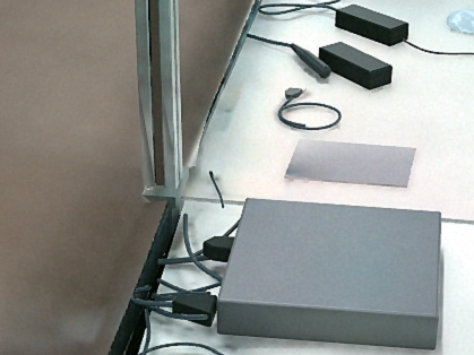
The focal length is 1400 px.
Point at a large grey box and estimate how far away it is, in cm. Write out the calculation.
Location: (313, 268)
Endpoints: (226, 265), (439, 281)
Span in pixels = √((439 - 226)² + (281 - 265)²) = 214 px
True span ≈ 21.9 cm
Distance from the camera = focal length · true span / span in pixels = 1400 · 21.9 / 214 = 143.3 cm
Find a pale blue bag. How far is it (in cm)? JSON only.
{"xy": [463, 24], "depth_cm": 215.6}
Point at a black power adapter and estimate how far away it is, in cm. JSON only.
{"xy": [353, 62], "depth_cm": 195.0}
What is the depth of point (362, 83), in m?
1.943
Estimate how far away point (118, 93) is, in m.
1.863
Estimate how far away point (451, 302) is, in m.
1.475
